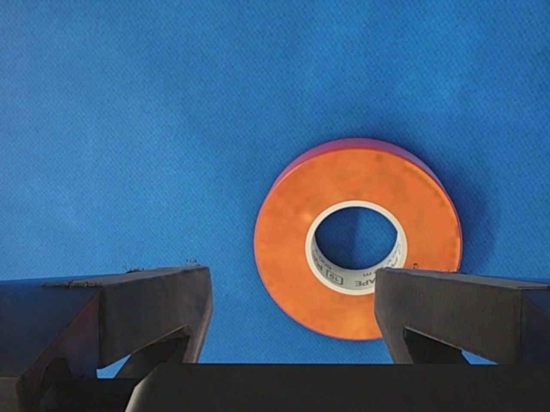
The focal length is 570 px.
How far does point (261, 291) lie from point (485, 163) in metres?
0.100

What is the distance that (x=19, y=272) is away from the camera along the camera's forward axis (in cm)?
24.8

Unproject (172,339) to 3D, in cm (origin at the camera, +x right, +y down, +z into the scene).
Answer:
(-2.2, 2.9, 12.3)

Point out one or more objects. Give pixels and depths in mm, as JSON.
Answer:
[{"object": "orange-red tape roll", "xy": [355, 165], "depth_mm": 195}]

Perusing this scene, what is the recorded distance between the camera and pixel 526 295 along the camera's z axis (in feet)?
0.237

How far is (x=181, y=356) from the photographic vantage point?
0.387ft

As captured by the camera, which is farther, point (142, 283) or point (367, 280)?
point (367, 280)

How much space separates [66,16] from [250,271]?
121 millimetres

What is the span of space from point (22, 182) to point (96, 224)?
0.115 feet

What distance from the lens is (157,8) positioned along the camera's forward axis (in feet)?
0.683

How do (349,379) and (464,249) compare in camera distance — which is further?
(464,249)

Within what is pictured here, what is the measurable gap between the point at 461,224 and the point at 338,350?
0.073m

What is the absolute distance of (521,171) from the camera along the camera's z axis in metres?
0.207

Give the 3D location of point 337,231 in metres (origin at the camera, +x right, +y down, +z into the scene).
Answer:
(0.025, 0.010, 0.223)

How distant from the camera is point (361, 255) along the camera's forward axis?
22.5cm

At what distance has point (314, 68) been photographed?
207 millimetres

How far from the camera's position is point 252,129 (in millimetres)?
216

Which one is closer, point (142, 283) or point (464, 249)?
point (142, 283)
